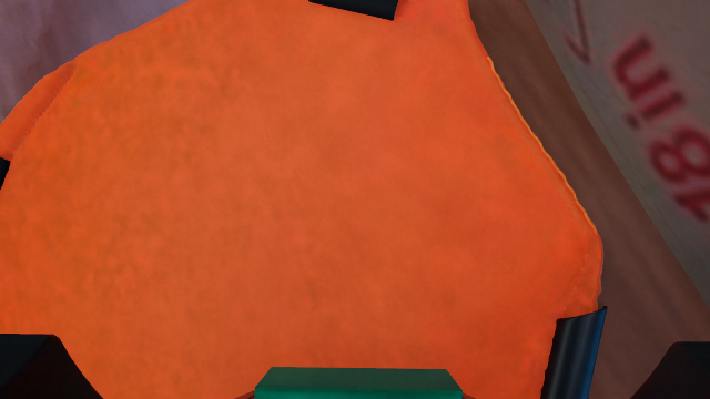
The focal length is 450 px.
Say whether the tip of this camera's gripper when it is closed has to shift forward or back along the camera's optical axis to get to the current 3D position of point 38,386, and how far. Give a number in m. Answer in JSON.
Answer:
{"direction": "back", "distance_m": 0.105}

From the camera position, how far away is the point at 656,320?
210mm

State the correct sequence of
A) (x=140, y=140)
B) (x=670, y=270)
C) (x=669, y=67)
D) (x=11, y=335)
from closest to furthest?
(x=11, y=335) → (x=669, y=67) → (x=670, y=270) → (x=140, y=140)

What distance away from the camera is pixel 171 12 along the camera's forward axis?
24.3cm

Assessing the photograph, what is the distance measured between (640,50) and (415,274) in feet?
0.436

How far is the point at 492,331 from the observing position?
212mm

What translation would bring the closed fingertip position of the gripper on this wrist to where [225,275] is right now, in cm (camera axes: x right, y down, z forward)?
(-6.4, -3.0, 7.2)

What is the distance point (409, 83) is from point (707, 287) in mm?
166

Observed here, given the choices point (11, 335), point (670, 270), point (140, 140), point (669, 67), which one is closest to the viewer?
point (11, 335)

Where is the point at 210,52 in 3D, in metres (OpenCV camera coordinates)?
(-0.077, -0.078, 0.239)

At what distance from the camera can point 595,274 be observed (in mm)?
208

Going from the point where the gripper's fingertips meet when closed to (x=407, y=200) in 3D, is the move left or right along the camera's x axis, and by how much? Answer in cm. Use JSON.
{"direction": "right", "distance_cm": 2.6}

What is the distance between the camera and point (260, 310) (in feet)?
0.724

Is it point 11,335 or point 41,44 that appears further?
point 41,44

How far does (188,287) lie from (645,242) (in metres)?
0.223

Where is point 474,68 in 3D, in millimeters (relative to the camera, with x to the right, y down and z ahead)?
(60, -67, 229)

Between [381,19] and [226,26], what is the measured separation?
0.082 metres

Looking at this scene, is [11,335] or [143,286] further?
[143,286]

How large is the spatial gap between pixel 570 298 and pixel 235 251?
0.534ft

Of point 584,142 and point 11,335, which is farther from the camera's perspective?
point 584,142

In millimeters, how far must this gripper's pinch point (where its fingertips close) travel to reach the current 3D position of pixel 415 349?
67

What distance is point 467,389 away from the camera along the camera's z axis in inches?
8.23

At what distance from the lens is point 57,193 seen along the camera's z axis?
0.236 m

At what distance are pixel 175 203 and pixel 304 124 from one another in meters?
0.077

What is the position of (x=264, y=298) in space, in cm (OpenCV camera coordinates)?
(-4.4, 4.9, 22.1)

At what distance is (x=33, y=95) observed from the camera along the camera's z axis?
0.240 m

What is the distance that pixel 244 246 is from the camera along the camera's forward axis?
225 millimetres
